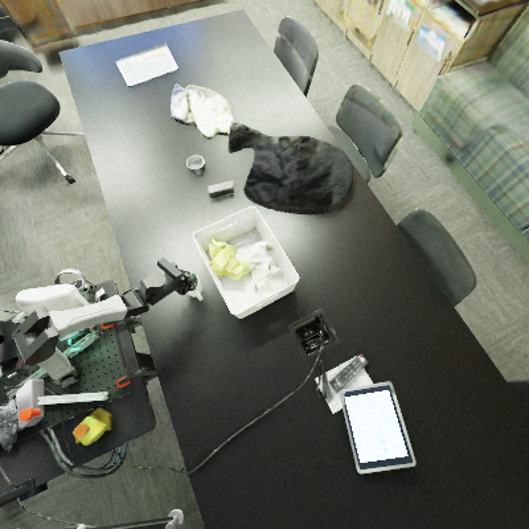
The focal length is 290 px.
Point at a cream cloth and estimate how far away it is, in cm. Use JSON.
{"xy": [208, 103], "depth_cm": 157.1}
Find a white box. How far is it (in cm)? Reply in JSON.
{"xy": [244, 229], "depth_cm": 131.2}
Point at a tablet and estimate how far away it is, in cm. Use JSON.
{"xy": [365, 407], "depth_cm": 103.5}
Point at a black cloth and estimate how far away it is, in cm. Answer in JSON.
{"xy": [291, 188], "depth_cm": 138.7}
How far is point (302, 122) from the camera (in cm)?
161.8
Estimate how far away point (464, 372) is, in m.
1.146
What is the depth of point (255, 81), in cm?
172.8
